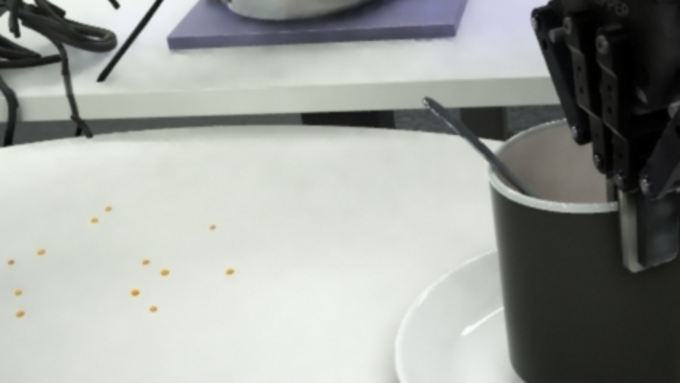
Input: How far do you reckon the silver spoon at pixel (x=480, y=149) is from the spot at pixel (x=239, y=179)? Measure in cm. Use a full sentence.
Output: The silver spoon at pixel (x=480, y=149) and the spot at pixel (x=239, y=179) sit about 31.4cm from each other.
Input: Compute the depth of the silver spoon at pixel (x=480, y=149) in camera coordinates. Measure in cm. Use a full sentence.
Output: From the lens, the silver spoon at pixel (x=480, y=149) is about 49.7cm away.
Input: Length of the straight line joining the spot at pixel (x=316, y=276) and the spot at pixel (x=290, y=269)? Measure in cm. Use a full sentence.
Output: The segment joining the spot at pixel (x=316, y=276) and the spot at pixel (x=290, y=269) has a length of 1.9cm.
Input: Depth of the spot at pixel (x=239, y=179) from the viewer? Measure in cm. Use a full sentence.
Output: The camera sees the spot at pixel (x=239, y=179) at a depth of 78.4cm.
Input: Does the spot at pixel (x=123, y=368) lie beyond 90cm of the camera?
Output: no
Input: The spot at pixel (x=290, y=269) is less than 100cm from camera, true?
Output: yes
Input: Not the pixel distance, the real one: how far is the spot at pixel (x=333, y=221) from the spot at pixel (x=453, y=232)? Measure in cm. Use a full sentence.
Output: Measured in 3D, the distance from the spot at pixel (x=333, y=221) to the spot at pixel (x=453, y=232) is 7.7cm.
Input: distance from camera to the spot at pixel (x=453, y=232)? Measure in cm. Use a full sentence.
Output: The camera's distance to the spot at pixel (x=453, y=232) comes out to 68.6cm.
